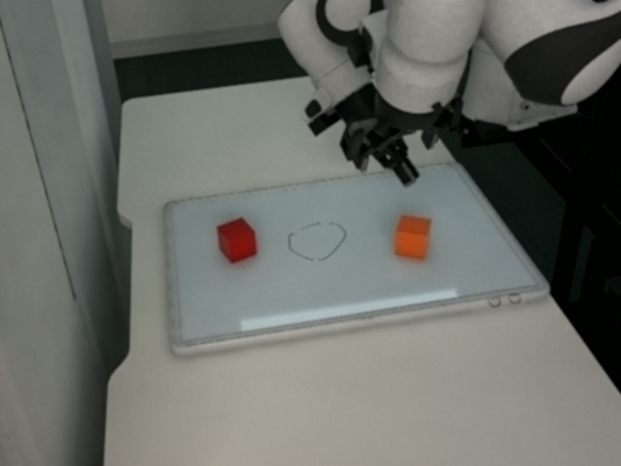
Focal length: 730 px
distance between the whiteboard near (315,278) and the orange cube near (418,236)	181 millimetres
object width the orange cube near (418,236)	59 millimetres
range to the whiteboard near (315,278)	1195 millimetres
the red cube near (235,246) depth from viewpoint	1225 millimetres
